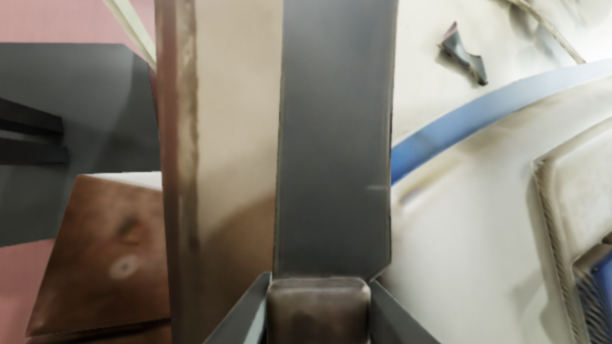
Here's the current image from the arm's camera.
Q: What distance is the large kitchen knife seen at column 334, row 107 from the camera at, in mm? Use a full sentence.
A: The picture puts the large kitchen knife seen at column 334, row 107 at a depth of 67 millimetres.
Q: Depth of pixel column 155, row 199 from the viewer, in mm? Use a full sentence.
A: Measured from the camera, pixel column 155, row 199 is 273 millimetres away.
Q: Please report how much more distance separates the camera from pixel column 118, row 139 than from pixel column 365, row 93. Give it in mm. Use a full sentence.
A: How much farther pixel column 118, row 139 is than pixel column 365, row 93 from the camera: 762 millimetres.
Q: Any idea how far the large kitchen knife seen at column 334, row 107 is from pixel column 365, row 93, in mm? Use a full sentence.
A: The large kitchen knife seen at column 334, row 107 and pixel column 365, row 93 sit about 9 millimetres from each other.
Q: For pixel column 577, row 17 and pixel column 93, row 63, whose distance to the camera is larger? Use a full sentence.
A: Checking pixel column 577, row 17 against pixel column 93, row 63, the farther from the camera turns out to be pixel column 93, row 63.
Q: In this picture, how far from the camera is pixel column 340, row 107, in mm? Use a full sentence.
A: The estimated depth of pixel column 340, row 107 from the camera is 67 millimetres.
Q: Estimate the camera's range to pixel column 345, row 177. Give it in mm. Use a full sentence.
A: Measured from the camera, pixel column 345, row 177 is 67 millimetres away.
